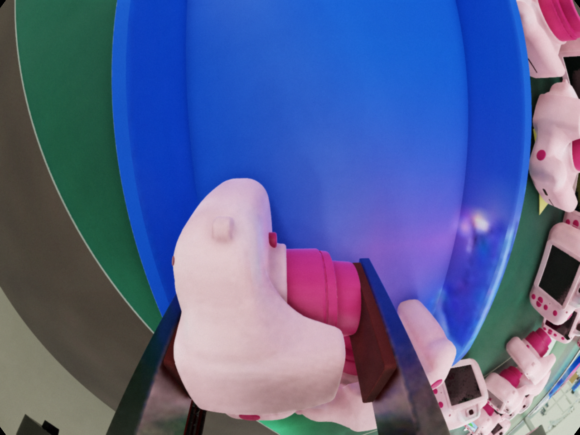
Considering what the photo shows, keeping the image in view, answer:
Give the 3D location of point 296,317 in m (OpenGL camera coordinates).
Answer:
(0.001, -0.022, -0.052)

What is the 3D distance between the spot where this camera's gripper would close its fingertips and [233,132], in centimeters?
6.4

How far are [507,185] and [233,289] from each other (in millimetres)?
121

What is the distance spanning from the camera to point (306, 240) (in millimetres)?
113

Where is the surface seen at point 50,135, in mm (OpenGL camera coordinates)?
(-138, 47, -88)

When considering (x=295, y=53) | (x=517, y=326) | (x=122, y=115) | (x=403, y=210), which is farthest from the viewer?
(x=517, y=326)

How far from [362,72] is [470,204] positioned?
0.085 m

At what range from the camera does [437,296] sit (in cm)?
13.1

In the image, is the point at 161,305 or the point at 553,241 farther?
the point at 553,241

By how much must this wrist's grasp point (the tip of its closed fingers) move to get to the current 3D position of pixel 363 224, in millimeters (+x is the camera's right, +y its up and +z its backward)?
(37, 22, -24)

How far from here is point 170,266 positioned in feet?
0.288

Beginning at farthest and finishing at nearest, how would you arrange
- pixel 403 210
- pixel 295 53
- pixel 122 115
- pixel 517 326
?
pixel 517 326
pixel 403 210
pixel 295 53
pixel 122 115

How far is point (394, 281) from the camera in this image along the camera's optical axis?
0.407 ft

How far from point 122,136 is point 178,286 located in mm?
55

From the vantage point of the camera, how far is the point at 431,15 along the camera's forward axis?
77 millimetres

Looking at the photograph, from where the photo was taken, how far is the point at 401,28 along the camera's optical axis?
80mm

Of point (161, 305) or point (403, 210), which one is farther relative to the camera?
point (403, 210)

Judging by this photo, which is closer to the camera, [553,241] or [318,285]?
[318,285]

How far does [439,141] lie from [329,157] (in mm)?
56

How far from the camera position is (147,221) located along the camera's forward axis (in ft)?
0.249

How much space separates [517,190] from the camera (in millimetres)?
78

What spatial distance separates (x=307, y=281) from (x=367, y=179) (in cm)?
5.9

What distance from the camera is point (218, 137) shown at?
0.095m

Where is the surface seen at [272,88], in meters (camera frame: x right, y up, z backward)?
(-0.007, 0.052, -0.090)

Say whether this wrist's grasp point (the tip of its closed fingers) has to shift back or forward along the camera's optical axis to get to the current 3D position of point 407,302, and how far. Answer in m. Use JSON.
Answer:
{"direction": "forward", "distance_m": 0.038}

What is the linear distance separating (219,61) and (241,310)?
93mm

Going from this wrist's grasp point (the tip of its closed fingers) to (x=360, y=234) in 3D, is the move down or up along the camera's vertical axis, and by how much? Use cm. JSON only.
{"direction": "up", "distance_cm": 1.8}
